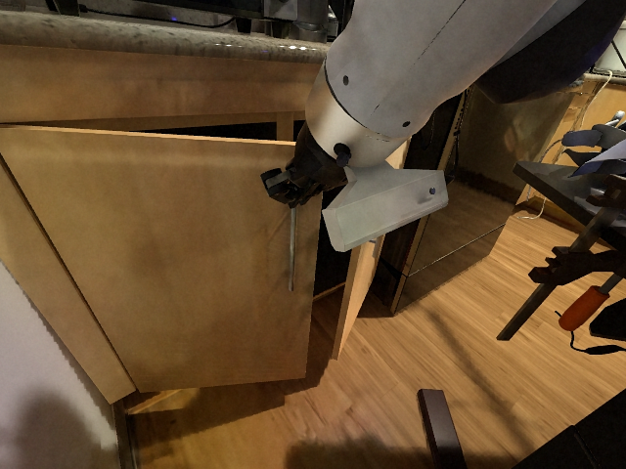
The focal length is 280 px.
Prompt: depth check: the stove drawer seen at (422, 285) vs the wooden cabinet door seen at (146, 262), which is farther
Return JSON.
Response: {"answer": "stove drawer"}

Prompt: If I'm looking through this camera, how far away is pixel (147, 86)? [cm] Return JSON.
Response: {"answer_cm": 41.0}

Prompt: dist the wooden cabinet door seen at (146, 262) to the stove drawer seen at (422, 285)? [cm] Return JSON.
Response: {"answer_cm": 94.7}

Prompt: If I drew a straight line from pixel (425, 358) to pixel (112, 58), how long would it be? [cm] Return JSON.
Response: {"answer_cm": 108.9}

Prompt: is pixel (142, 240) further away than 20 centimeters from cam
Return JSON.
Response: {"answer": true}

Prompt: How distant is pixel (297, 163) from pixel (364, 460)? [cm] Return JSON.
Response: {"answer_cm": 79.5}

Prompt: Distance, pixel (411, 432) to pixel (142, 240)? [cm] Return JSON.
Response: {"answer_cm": 82.8}

